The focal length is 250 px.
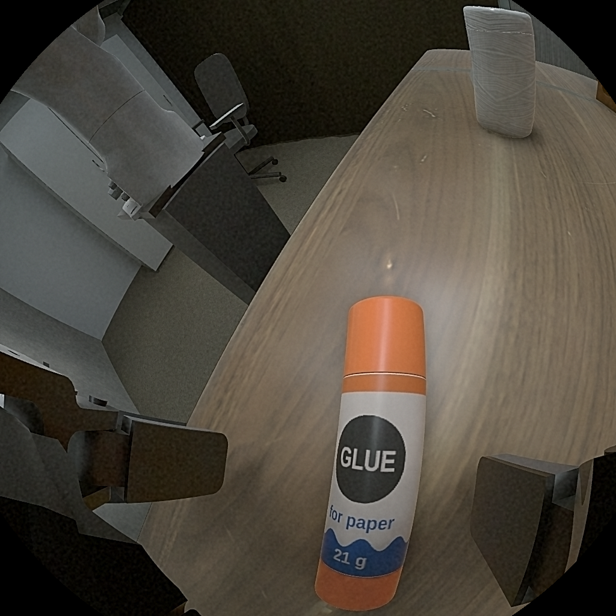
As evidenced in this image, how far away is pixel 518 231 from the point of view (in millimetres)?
92

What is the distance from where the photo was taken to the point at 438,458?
2.81 inches

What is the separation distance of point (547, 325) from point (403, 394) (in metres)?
0.074

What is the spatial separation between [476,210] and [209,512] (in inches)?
8.13

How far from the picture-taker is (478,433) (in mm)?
69

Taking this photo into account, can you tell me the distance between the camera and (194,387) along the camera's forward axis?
1247 mm

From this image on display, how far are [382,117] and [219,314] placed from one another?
1.367 m

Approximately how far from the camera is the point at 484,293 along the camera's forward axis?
9.0 cm

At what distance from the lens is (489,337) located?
8.2 cm

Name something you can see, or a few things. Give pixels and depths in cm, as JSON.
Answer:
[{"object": "white roll", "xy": [495, 103], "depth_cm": 10.0}, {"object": "glue stick", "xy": [390, 429], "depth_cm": 6.1}]

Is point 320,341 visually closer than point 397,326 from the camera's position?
No

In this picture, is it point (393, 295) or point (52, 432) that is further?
point (393, 295)

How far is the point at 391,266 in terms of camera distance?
0.371 feet

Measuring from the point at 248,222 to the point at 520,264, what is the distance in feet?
1.307

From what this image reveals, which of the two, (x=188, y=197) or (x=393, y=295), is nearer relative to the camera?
(x=393, y=295)

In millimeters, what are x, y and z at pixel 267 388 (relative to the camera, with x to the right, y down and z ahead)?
(-18, 37, 111)

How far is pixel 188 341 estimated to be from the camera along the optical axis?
4.646 feet

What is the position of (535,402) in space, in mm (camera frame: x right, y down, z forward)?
(85, 35, 63)
